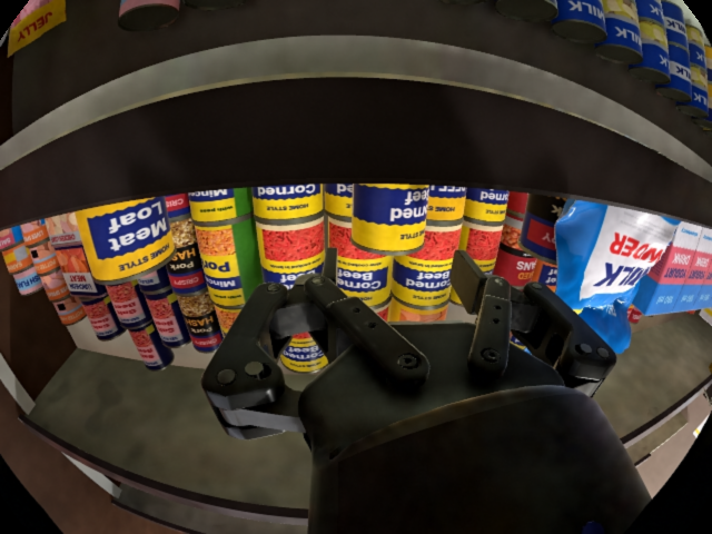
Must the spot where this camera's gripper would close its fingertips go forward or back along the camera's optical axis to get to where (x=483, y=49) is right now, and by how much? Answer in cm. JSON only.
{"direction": "forward", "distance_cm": 6.3}

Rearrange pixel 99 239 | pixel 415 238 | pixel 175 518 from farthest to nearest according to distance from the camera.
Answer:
1. pixel 175 518
2. pixel 415 238
3. pixel 99 239

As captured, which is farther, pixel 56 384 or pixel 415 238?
pixel 56 384

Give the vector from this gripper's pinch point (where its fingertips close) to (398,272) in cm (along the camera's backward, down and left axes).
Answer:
(-10.8, 1.0, -1.8)

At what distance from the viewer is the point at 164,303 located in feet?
0.965

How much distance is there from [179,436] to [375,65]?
1.448 feet

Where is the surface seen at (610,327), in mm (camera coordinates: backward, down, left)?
(-159, 46, -195)

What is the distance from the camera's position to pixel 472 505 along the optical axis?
2.6 centimetres

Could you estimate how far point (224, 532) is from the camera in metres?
0.391

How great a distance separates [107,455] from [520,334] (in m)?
0.495

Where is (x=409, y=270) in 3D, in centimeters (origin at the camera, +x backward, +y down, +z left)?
(-26.8, 0.4, -5.0)

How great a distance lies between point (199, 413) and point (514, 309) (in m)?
0.415

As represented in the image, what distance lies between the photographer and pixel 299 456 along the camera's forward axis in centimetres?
29.6

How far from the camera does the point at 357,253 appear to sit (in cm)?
25.4

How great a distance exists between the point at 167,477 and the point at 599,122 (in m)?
0.481

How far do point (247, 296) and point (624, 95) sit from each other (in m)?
0.575

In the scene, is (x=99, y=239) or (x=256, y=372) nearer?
(x=256, y=372)

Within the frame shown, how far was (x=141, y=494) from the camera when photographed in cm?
41.5

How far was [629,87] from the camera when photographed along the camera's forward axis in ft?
0.760

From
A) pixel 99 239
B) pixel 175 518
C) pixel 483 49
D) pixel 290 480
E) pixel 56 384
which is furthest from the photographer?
pixel 175 518

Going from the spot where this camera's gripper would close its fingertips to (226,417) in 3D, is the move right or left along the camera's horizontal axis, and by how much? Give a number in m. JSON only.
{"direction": "left", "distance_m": 0.062}

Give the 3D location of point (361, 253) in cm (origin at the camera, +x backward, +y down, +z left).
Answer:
(-25.4, -1.2, -0.4)

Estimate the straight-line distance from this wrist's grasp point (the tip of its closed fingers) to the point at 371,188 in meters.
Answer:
0.044

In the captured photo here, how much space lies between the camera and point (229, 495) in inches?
9.30

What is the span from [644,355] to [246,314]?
723 millimetres

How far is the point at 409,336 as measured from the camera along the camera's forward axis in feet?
0.304
